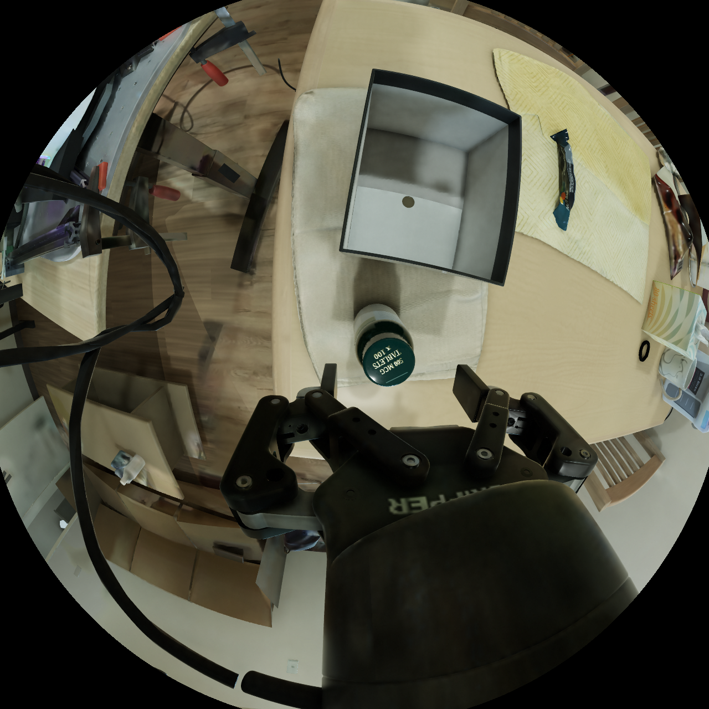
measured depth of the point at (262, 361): 114.2 centimetres
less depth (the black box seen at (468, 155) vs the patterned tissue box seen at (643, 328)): The black box
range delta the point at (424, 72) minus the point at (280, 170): -59.5 centimetres
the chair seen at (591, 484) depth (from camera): 45.1 centimetres
